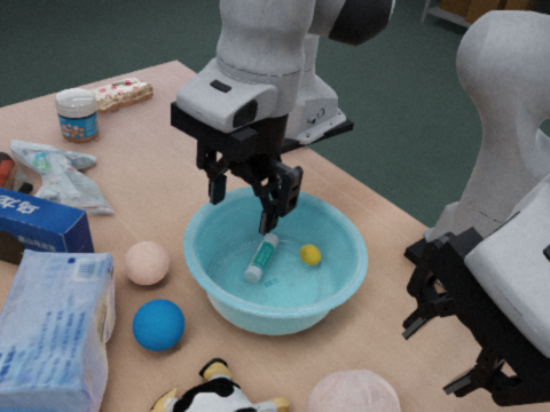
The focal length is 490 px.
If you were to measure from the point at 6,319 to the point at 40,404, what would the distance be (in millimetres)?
99

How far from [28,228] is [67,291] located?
12.8 centimetres

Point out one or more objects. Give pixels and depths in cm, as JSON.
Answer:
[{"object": "light blue tissue pack", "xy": [67, 341], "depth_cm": 52.2}, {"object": "crumpled plastic packet", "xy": [65, 180], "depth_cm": 80.0}, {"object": "blue ball", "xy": [166, 327], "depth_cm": 58.8}]

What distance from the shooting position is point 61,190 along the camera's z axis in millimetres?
781

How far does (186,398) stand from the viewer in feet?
1.765

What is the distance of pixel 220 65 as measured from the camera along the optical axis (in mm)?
477

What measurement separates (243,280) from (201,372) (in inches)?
6.60

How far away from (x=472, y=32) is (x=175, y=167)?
563mm

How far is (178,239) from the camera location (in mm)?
774

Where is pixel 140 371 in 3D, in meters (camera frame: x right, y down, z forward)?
(-0.161, 0.199, 0.598)

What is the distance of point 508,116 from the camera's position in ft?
1.822

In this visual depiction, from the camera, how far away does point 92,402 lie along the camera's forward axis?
51.7cm

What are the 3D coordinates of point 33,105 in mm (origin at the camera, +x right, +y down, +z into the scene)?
(-491, -205, 1028)

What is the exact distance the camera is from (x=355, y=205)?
0.882 m

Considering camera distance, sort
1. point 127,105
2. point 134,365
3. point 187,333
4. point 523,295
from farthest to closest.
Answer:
point 127,105 → point 187,333 → point 134,365 → point 523,295

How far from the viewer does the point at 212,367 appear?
578mm

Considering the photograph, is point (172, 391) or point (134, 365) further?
point (134, 365)

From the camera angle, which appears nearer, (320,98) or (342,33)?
(342,33)
